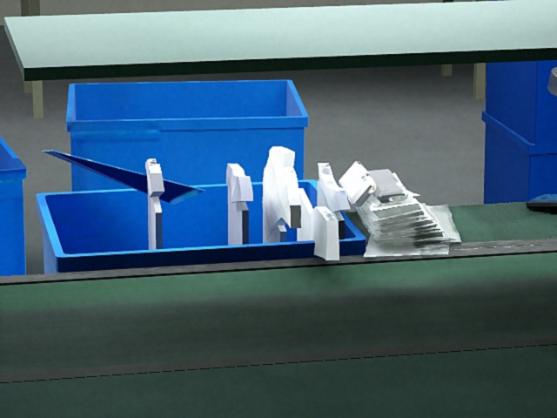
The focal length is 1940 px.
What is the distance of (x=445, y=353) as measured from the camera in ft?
10.204

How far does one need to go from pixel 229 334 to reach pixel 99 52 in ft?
1.722

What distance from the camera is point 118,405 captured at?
2.892 m

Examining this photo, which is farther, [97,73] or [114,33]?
[114,33]

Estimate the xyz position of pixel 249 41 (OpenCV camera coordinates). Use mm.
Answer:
(-47, -269, 3116)

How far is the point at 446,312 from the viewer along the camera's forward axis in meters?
3.320

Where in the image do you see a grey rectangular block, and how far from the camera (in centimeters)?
(384, 192), 363.4 centimeters

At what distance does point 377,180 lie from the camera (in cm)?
375.5

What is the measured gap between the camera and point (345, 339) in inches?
125.45

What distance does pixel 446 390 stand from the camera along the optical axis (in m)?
2.954

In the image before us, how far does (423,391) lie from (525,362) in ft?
0.696

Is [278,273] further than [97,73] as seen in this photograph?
Yes

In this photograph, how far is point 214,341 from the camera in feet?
10.410

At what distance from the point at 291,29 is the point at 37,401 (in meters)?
0.765

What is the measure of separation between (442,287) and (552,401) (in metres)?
0.573

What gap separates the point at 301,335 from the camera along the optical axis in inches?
126.08

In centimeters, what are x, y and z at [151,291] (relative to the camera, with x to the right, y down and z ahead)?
(-22.3, 14.5, 342.7)

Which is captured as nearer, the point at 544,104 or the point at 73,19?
the point at 73,19
